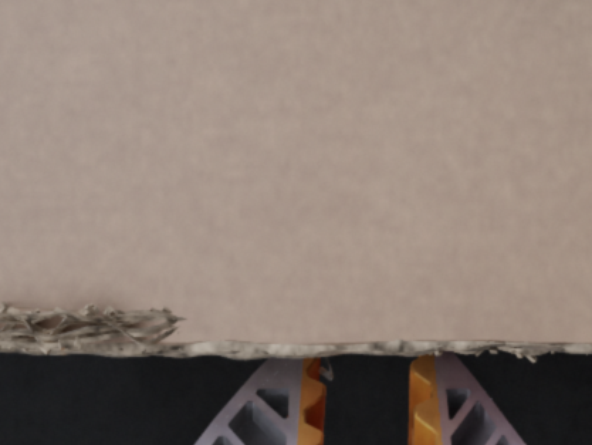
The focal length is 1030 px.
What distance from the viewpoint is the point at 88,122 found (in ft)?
0.26

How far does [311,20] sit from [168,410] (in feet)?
0.33

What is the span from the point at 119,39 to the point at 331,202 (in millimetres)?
20

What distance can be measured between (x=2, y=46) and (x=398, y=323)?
3.7cm

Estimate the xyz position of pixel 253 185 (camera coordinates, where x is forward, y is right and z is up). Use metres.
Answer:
(0.078, -0.003, 0.003)

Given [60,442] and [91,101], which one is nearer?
[91,101]

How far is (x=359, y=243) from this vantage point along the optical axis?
3.04 inches

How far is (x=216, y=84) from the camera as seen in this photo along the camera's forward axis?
78 millimetres

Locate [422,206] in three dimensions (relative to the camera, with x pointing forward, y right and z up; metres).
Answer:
(0.077, 0.009, 0.001)

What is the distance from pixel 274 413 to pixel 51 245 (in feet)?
0.08

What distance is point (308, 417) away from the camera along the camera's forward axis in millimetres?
92

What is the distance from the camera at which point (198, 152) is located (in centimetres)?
7.8

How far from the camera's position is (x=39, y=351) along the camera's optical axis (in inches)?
3.18

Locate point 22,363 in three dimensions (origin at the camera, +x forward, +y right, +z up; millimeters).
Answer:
(167, -44, -22)

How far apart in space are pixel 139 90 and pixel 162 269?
1.4 centimetres

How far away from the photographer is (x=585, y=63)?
0.07 meters

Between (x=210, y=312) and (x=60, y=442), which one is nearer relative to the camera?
(x=210, y=312)

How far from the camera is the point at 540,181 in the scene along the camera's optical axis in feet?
0.25

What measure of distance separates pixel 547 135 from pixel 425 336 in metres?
0.02

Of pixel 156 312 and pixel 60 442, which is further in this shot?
pixel 60 442

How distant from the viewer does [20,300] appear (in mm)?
80
